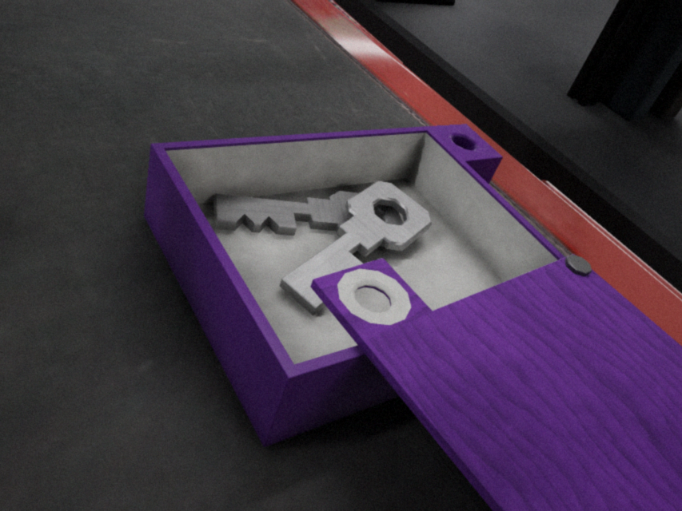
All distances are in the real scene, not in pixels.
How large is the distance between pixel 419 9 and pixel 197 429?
0.55m

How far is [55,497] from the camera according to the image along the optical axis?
0.431 ft

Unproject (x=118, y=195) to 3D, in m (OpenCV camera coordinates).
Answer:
(-0.073, -0.020, 0.207)

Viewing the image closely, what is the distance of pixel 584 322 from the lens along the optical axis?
0.17 m

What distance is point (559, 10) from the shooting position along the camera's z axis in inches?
29.73

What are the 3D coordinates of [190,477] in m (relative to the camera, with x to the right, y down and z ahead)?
(-0.034, 0.050, 0.142)

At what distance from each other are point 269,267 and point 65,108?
109 mm

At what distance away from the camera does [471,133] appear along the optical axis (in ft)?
0.82

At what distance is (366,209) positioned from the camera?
214mm

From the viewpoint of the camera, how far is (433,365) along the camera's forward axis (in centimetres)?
14.4

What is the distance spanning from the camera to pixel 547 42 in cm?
64.3

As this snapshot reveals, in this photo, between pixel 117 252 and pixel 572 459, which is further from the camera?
pixel 117 252

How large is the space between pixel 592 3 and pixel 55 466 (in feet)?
2.93

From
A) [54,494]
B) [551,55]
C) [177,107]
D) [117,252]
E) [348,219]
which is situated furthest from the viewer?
[551,55]

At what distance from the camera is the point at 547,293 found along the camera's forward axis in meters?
0.18

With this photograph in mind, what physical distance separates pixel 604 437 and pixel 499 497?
0.117ft

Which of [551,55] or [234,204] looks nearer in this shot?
[234,204]
